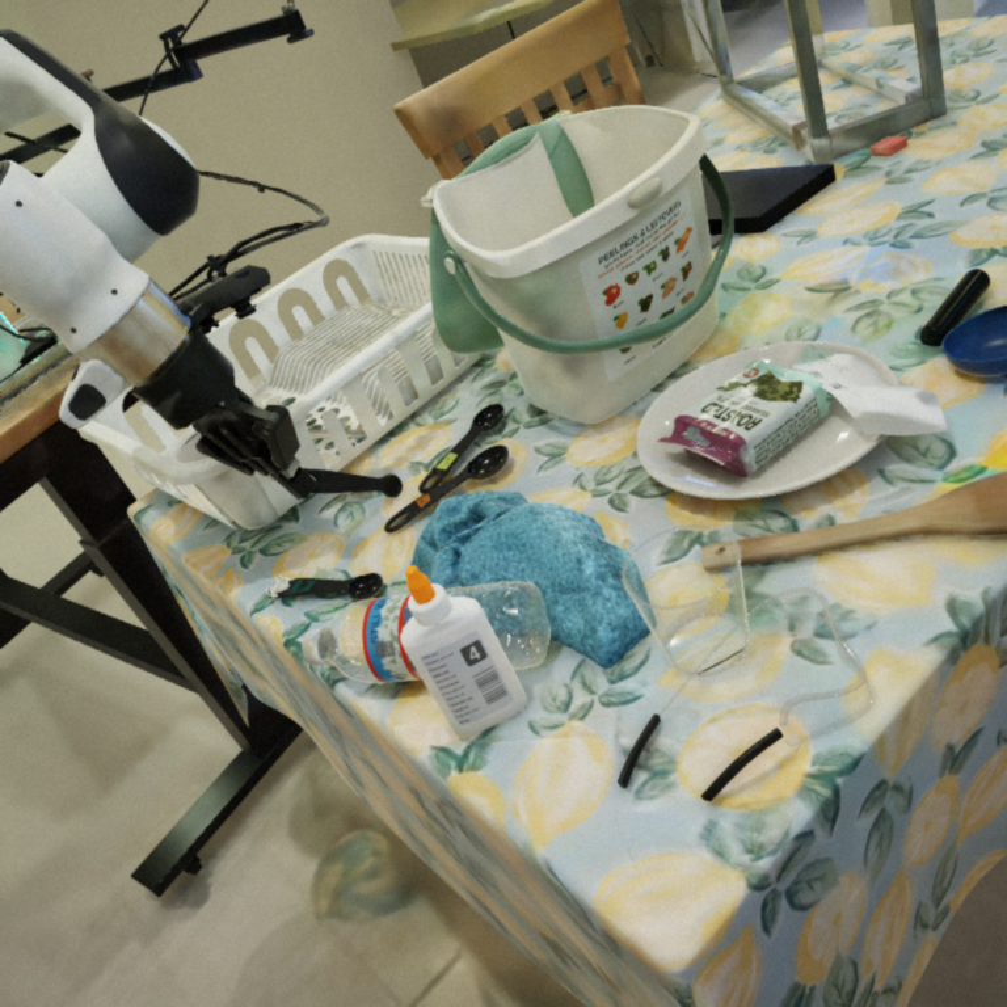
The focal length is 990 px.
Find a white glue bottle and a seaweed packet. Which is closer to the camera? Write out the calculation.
White glue bottle: pixel (479, 658), depth ~ 67.6 cm
Seaweed packet: pixel (753, 425), depth ~ 80.7 cm
Depths: 67.6 < 80.7
Closer to the camera: white glue bottle
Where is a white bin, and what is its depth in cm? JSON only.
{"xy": [602, 243], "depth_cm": 87.2}
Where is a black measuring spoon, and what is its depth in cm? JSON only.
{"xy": [391, 491], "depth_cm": 100.7}
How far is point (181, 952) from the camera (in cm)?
160.2
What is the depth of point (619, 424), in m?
0.96
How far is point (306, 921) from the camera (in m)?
1.56
